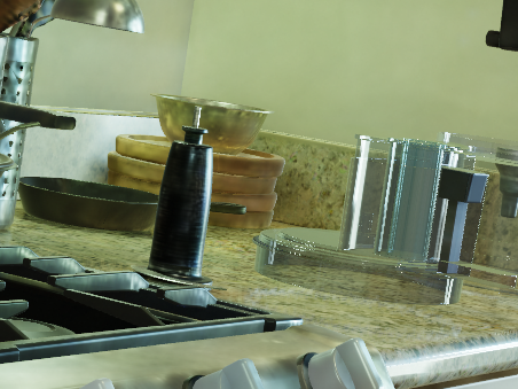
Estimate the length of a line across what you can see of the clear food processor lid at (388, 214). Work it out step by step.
Physical size ≈ 12.0 cm
Endpoints: (380, 301), (394, 164)
Size in pixels = sqrt((394 - 380)^2 + (301 - 164)^2) = 138 px
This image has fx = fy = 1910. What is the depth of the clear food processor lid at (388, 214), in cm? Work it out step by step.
Depth = focal length * physical size / size in pixels = 1910 * 12.0 / 138 = 166.1 cm
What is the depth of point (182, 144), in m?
1.563
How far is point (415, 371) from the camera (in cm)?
144.0
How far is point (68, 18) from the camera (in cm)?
172.5
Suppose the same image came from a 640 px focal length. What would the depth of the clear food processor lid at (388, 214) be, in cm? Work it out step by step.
Depth = focal length * physical size / size in pixels = 640 * 12.0 / 138 = 55.7 cm
